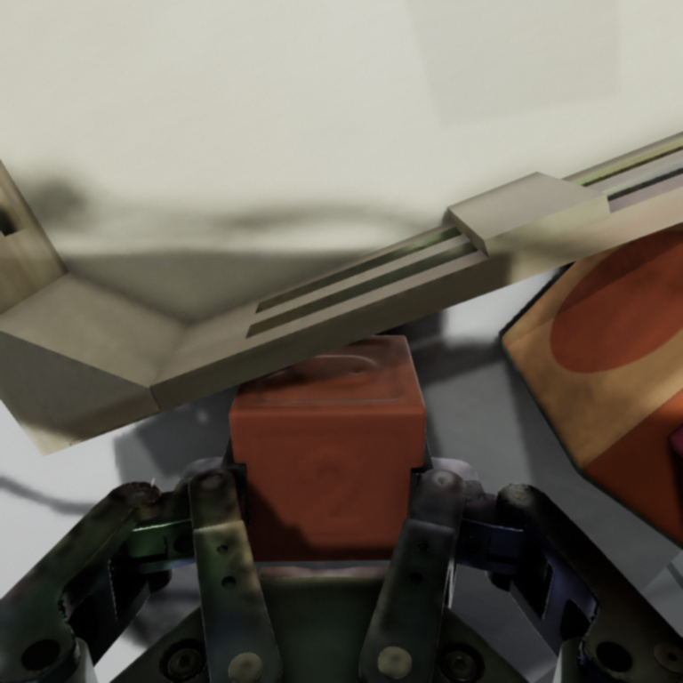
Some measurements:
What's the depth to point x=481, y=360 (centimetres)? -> 20.4 centimetres
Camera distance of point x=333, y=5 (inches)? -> 6.1 inches
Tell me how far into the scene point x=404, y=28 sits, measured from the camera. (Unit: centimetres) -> 15.8 centimetres
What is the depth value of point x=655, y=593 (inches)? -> 37.0 inches
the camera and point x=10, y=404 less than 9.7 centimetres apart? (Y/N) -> N
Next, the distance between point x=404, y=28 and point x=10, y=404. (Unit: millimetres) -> 152 millimetres
